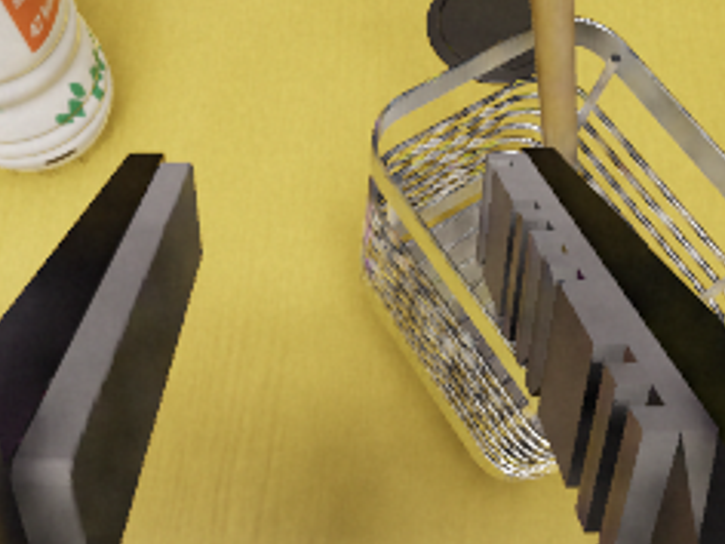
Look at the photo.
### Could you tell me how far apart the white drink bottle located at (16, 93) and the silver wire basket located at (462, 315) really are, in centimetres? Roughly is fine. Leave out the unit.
17

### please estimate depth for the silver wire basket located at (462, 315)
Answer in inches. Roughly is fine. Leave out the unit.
11

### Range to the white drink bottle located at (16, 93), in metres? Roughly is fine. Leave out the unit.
0.24

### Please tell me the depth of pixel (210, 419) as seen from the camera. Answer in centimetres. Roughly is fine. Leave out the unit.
26

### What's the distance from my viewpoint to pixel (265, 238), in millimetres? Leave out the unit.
287

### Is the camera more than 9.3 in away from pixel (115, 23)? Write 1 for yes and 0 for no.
1

